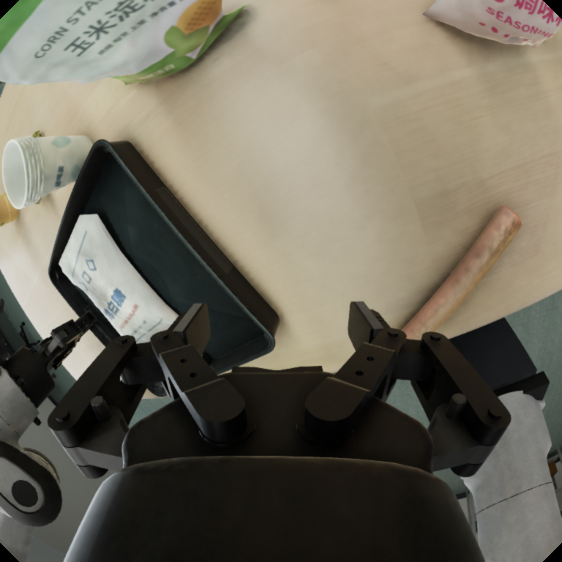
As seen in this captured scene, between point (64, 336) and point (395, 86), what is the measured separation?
43.8cm

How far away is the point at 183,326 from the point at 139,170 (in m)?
0.179

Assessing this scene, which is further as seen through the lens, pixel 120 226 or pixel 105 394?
pixel 120 226

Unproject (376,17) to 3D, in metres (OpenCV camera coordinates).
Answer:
(0.074, -0.205, 0.123)

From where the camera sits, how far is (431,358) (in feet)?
0.288

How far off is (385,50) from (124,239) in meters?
0.322

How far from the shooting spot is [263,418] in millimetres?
63

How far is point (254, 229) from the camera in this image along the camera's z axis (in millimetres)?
236

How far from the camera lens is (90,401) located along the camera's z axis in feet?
0.198

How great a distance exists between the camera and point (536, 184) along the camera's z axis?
0.485 ft

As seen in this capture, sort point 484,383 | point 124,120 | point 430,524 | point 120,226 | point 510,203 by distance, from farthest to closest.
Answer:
point 120,226 → point 124,120 → point 510,203 → point 484,383 → point 430,524

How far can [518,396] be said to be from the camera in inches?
9.07

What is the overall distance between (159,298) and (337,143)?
0.254 meters

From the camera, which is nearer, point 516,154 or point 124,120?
point 516,154

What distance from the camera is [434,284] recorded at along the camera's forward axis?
0.723ft

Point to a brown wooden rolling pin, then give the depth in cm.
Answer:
[468, 282], 18.5 cm

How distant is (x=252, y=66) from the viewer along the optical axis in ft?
0.541

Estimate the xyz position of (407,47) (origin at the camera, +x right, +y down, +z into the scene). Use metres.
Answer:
(0.098, -0.180, 0.130)

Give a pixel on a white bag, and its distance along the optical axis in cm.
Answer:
(113, 295), 28.1 cm
